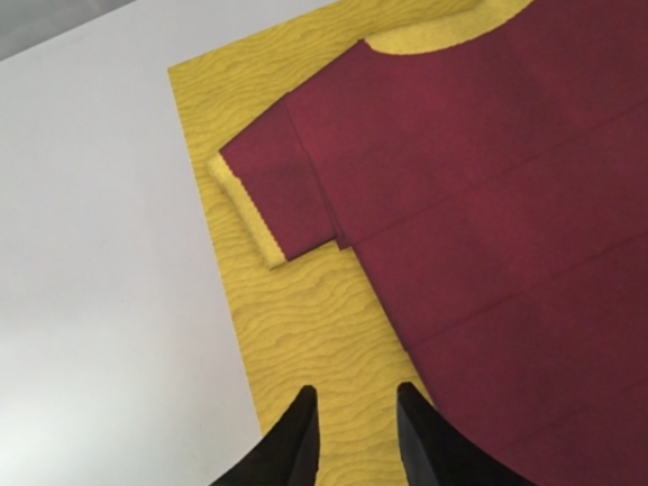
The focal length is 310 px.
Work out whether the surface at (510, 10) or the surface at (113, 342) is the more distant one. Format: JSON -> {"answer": "surface at (113, 342)"}
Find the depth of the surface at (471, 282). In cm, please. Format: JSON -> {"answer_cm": 18.4}
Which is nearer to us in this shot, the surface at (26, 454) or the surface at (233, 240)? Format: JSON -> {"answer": "surface at (233, 240)"}
